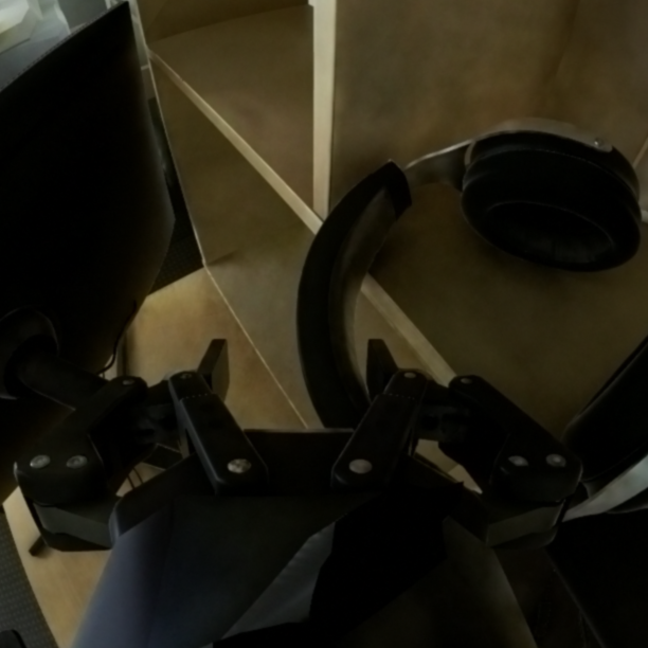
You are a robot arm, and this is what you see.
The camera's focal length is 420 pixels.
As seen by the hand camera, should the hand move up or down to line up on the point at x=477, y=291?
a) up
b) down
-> a
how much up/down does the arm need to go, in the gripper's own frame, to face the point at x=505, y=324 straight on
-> up by 0.4 cm
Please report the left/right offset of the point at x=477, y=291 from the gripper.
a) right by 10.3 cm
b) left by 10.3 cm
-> a
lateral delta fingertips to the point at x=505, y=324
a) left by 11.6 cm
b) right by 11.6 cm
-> b
